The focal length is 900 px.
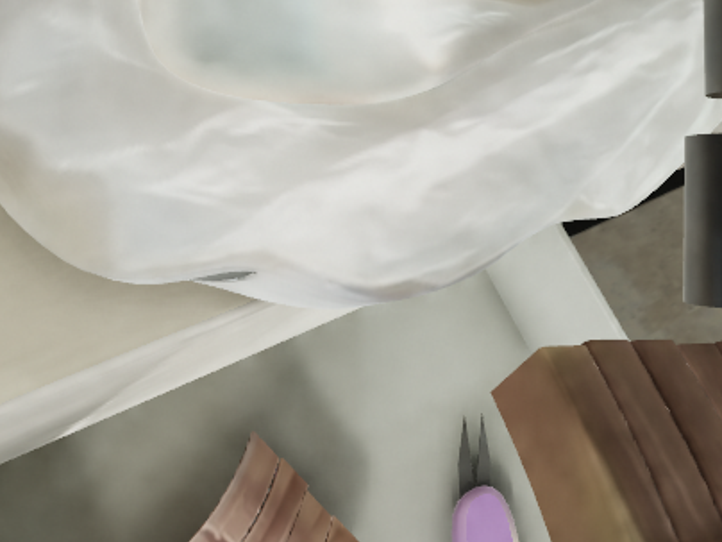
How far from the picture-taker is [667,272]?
3.655ft

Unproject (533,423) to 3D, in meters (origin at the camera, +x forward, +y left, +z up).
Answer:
(0.123, -0.024, -0.021)

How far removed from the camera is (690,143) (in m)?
0.121

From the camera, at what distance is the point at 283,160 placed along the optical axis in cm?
19.9

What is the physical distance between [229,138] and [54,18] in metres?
0.043

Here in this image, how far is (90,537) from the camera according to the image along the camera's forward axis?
0.979ft

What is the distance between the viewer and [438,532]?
1.014 feet

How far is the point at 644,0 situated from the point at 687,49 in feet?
0.061

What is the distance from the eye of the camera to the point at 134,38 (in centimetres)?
20.1

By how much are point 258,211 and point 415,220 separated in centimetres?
3.4

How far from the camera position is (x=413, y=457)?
0.317m

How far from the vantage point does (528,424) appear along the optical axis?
12.5cm

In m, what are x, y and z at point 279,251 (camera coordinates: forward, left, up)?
(0.197, 0.016, 0.005)

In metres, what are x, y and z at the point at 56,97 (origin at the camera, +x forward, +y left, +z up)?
(0.194, 0.061, 0.036)

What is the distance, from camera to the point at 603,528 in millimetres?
109

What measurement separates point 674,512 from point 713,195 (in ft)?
0.139
